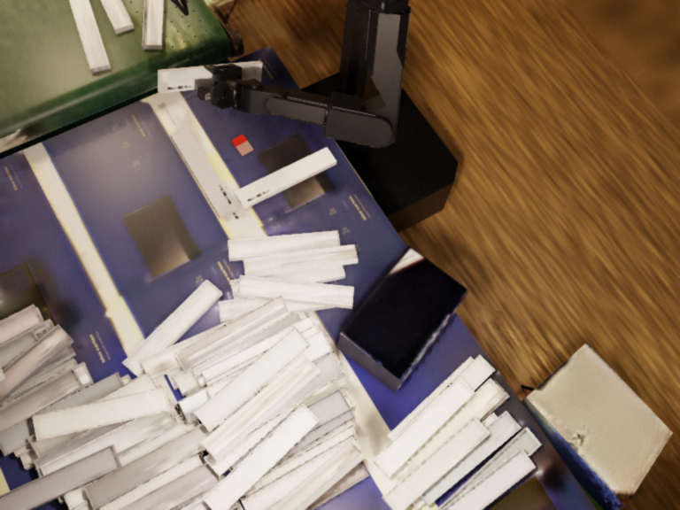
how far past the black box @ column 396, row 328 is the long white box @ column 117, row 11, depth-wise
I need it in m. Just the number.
0.34
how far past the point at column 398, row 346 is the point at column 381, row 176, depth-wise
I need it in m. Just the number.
0.85
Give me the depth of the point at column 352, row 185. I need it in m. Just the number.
2.18
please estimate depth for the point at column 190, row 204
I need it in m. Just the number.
2.12
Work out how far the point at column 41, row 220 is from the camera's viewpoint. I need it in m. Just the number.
2.07
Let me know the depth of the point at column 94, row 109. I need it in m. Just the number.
2.16
